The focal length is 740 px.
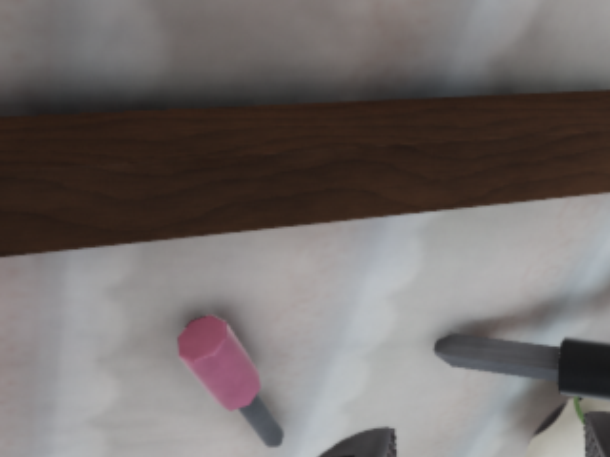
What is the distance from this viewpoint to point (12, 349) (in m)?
0.220

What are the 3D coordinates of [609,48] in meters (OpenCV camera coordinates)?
(0.076, -0.045, 0.171)

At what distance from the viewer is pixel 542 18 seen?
0.528ft

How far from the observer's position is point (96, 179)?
14.8 cm

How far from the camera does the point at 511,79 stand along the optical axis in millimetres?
174

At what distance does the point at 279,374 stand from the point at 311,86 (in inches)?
4.44

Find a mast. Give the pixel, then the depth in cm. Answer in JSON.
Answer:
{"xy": [86, 176], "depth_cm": 14.7}

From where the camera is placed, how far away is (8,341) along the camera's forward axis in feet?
0.712

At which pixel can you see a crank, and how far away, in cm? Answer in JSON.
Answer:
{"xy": [605, 376], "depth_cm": 21.5}

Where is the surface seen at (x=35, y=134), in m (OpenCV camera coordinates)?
(-0.049, -0.019, 0.151)

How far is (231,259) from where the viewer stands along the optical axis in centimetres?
20.7

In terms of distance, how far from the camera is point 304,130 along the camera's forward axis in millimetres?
156

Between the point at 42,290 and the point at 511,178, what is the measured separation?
0.119 meters

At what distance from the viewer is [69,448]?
259 millimetres

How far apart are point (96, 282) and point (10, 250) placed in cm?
4.8

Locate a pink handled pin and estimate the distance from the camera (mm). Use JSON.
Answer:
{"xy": [225, 362], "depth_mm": 212}
